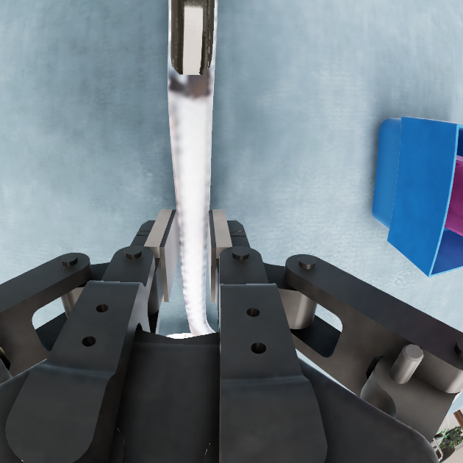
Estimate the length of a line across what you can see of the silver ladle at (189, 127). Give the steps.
Actual span ≈ 1.6 cm
Opposite edges: (169, 127), (211, 128)
Span in pixels = √((211 - 169)² + (128 - 127)²) = 42 px
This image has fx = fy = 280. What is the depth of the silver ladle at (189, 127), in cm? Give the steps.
Distance from the camera = focal length × actual span / span in pixels = 280 × 1.6 / 42 = 10.7 cm
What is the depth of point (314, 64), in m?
0.12
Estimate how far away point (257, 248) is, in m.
0.15
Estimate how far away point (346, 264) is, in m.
0.15
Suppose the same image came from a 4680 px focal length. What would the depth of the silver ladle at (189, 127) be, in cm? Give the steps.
Distance from the camera = focal length × actual span / span in pixels = 4680 × 1.6 / 42 = 178.3 cm
